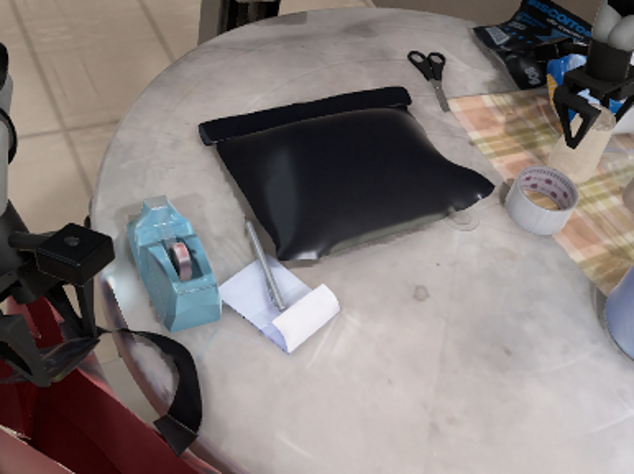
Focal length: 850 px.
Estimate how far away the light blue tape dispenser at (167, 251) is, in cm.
97.8
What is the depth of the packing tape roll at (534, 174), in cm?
111.2
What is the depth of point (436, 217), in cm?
108.3
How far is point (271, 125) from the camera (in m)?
1.159
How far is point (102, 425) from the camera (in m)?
1.030
